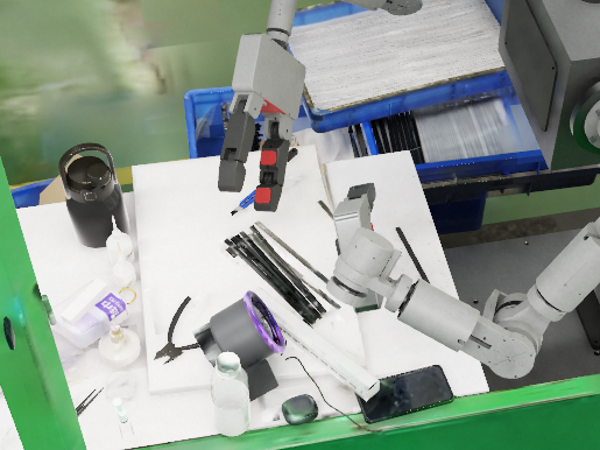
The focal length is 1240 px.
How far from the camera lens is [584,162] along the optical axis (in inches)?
81.97

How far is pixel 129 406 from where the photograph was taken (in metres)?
2.169

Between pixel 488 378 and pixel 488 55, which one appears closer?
pixel 488 378

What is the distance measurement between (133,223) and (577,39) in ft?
3.150

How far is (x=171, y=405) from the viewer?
2.169 m

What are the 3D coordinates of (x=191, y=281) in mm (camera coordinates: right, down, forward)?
(-202, 106, 2330)

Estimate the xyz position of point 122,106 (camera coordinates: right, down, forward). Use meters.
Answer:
(-0.533, -0.355, 3.785)

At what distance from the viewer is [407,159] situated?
2.555 m

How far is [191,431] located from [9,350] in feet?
1.499

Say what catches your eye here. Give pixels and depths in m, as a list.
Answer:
- black cylinder [226, 329]: 2.090 m
- long white railway carriage [344, 370]: 2.148 m

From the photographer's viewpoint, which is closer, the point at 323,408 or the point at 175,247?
the point at 323,408

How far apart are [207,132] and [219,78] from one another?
69.2cm

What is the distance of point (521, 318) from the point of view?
6.275 ft

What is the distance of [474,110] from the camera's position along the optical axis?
293.2 cm

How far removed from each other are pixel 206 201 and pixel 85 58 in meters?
1.616

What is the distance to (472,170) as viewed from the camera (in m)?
2.780

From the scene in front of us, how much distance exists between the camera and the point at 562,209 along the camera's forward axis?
11.396 feet

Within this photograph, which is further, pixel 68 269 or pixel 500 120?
pixel 500 120
